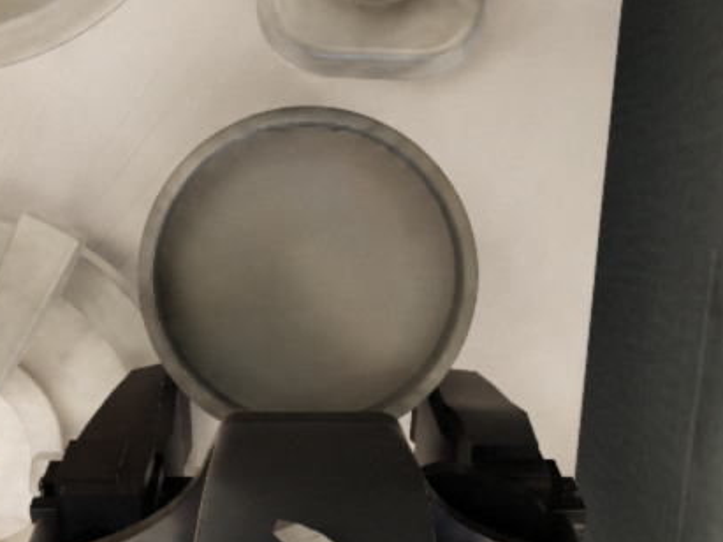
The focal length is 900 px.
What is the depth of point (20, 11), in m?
0.265
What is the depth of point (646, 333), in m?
0.370
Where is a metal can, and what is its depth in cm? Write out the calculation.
Location: (336, 249)
Edges: (137, 266), (478, 259)
Apparent span = sqrt((478 - 137)^2 + (266 - 259)^2) = 341 px
Actual span ≈ 6.4 cm
Depth = focal length * actual span / apparent span = 900 * 6.4 / 341 = 16.9 cm
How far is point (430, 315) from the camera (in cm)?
17.9
